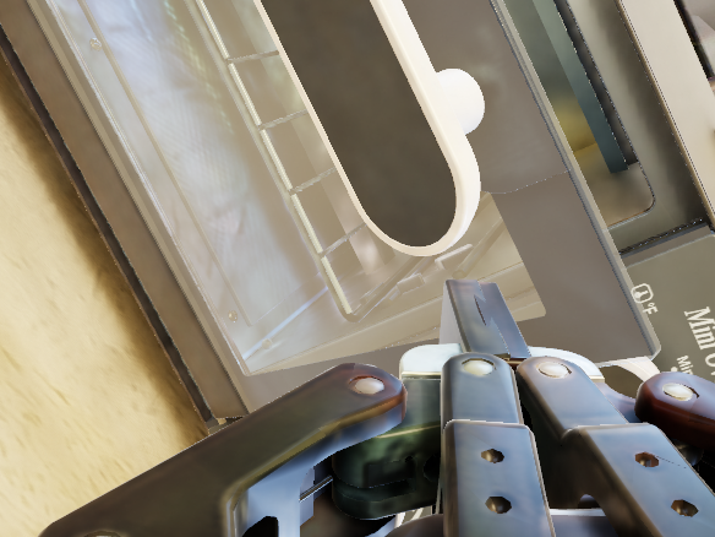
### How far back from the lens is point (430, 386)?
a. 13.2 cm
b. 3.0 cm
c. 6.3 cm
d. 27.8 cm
a.

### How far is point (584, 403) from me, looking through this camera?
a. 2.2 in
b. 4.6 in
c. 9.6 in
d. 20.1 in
b.

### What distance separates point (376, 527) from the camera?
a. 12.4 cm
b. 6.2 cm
a.

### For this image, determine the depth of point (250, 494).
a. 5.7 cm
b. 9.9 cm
b.

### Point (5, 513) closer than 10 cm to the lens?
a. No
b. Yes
a.

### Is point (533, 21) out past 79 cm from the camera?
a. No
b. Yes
a.

